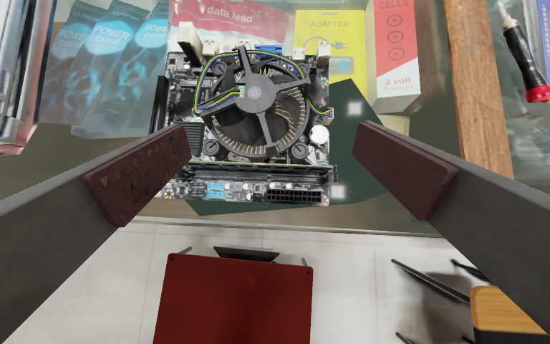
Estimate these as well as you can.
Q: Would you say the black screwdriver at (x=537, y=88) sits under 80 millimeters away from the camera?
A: no
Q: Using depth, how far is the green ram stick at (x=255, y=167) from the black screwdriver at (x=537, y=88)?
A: 296 millimeters
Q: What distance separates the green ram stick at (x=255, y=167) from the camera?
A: 153 millimeters
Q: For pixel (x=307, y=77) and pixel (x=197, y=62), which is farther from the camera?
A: pixel (x=197, y=62)
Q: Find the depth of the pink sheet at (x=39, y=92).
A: 192 millimeters
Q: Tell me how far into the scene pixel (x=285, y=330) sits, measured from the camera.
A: 607 millimeters
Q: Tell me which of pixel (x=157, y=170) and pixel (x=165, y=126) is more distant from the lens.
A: pixel (x=165, y=126)
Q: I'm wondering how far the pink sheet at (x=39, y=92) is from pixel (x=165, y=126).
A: 156 millimeters
